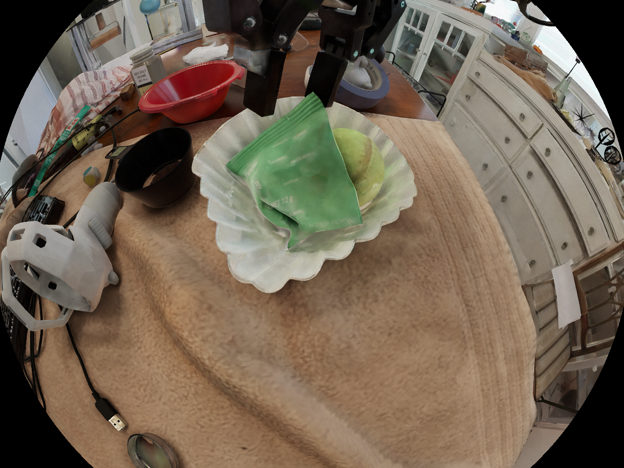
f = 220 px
Of the two, the white vr controller @ (76,256) and the spot at pixel (510,341), the farther is the spot at pixel (510,341).
Comparing how far the drawer @ (476,107) and the white crumpled tissue @ (195,55) are from the camera, the farther is the drawer.
The black measuring cup @ (161,150) appears at a camera distance of 18.5 cm.
